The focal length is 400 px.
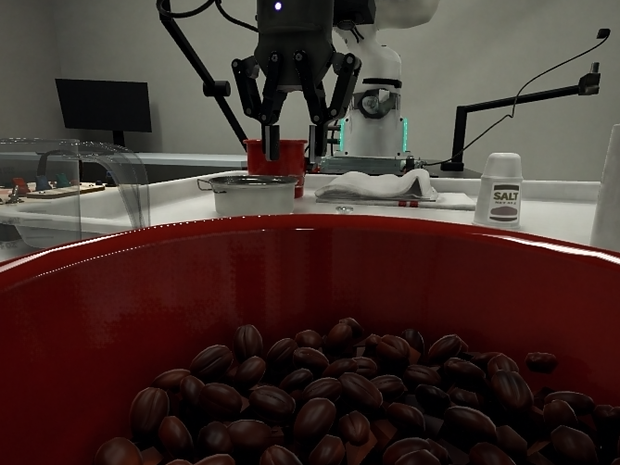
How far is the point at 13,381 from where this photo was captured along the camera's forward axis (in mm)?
72

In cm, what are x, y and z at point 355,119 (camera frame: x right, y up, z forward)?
(10.5, 25.9, 93.4)

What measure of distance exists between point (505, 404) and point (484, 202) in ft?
1.103

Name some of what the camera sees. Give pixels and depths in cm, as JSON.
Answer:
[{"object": "silver pot", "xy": [273, 195], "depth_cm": 42.1}, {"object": "white folded cloth", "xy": [348, 193], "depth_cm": 53.4}, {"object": "small white shaker", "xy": [489, 208], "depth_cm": 38.4}]

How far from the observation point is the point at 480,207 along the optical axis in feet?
1.289

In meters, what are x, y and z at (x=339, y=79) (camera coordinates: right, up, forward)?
(0.028, 0.146, 0.387)

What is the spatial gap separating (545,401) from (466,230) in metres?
0.053

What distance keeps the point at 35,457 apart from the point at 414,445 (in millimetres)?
69

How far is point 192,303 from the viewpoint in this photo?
110 mm

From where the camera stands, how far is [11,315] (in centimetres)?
7.5

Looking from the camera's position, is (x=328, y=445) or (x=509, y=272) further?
(x=509, y=272)

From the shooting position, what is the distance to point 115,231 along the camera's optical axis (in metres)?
0.280

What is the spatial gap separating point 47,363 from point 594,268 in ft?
0.421

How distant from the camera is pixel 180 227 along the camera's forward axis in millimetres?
113

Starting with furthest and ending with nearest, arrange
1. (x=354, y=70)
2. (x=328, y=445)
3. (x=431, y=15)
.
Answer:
1. (x=431, y=15)
2. (x=354, y=70)
3. (x=328, y=445)

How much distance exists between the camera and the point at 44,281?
0.083 metres

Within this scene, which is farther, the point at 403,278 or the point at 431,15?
the point at 431,15

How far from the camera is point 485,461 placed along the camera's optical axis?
0.069 metres
